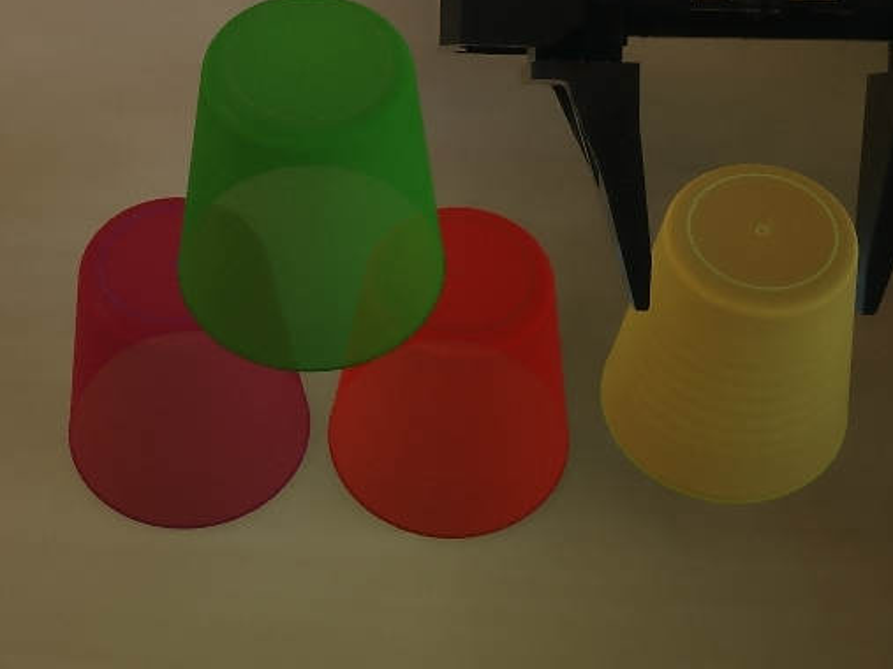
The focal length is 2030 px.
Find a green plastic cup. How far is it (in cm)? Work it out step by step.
Location: (265, 198)
Edge pixels: (188, 183), (432, 183)
Size in pixels = 432 - 188 = 244 px
Physical size ~ 6.5 cm
Depth = focal length * physical size / size in pixels = 2030 * 6.5 / 244 = 54.1 cm
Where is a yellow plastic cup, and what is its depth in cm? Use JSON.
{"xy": [745, 254], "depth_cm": 56.0}
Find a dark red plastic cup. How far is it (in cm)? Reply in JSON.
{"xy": [194, 432], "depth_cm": 58.9}
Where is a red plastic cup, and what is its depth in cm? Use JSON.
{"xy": [448, 449], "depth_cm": 59.0}
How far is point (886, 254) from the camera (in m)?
0.571
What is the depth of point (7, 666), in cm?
58.9
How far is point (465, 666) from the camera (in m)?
0.592
